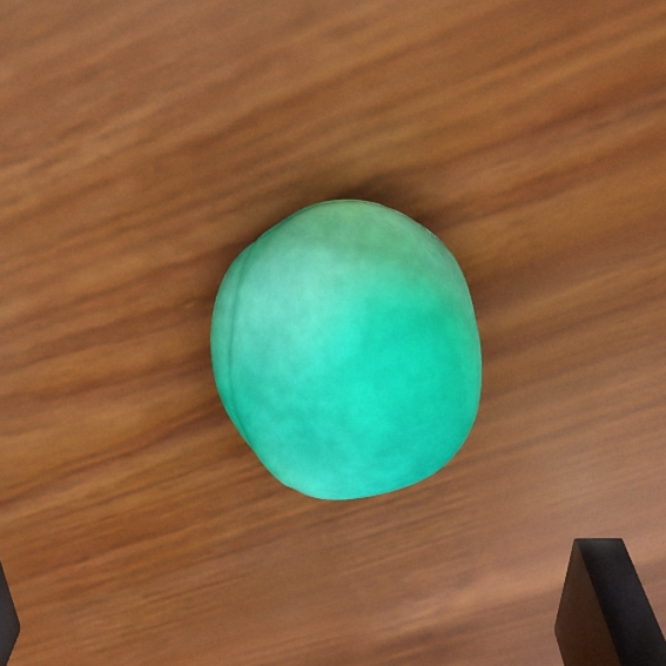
Estimate how far point [603, 654] lies from the green ball at [358, 298] in the physical scene. (in metres) Number only. Answer: 0.077
Point [617, 331] or point [361, 330]: which one is nearer the camera? Answer: point [361, 330]
Tell me how far into the scene the green ball at [358, 298] sits, measured from the camera. (in metres) Number only. Answer: 0.156
Guess how far point [603, 654] is from the lens. (in metres) Number only. Answer: 0.105
From where this photo was taken, how far away is point [570, 177] in metres? Number only. Answer: 0.199
